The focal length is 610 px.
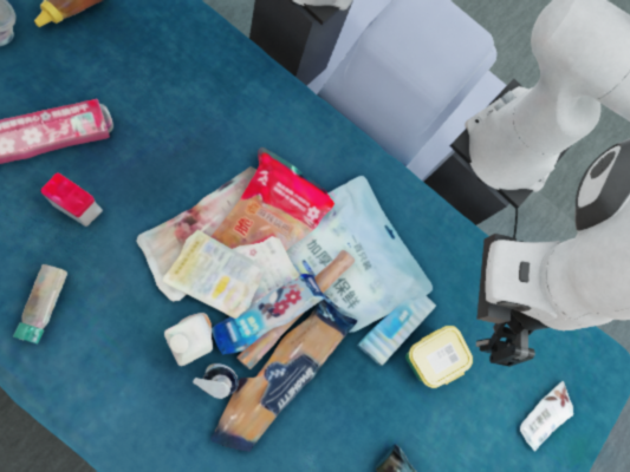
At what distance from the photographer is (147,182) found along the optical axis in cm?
100.8

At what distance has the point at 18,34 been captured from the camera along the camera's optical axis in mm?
1030

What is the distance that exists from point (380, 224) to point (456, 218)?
0.505 feet

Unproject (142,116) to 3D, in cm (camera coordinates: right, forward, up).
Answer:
(-29.2, 103.5, 20.3)

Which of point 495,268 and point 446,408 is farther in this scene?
point 446,408

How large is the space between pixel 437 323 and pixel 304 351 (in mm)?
241

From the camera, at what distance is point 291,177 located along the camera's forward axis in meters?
1.025

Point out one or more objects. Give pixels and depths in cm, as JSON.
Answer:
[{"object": "long pink-red packet", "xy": [19, 136], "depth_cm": 95.5}, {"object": "pale blue bag", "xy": [361, 299], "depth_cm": 101.3}, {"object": "white patterned packet", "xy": [543, 413], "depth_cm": 101.6}]

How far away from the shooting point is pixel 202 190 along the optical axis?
3.354ft

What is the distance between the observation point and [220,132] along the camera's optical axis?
1.054m

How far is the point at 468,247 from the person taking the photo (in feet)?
3.569

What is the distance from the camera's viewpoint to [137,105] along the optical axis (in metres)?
1.038

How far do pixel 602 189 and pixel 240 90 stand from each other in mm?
697

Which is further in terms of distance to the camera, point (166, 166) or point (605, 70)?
point (166, 166)

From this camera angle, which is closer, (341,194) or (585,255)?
(585,255)

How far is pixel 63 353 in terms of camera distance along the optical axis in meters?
0.919

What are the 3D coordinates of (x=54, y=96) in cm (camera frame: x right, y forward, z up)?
(-43.1, 101.5, 23.2)

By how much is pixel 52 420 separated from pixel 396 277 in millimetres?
572
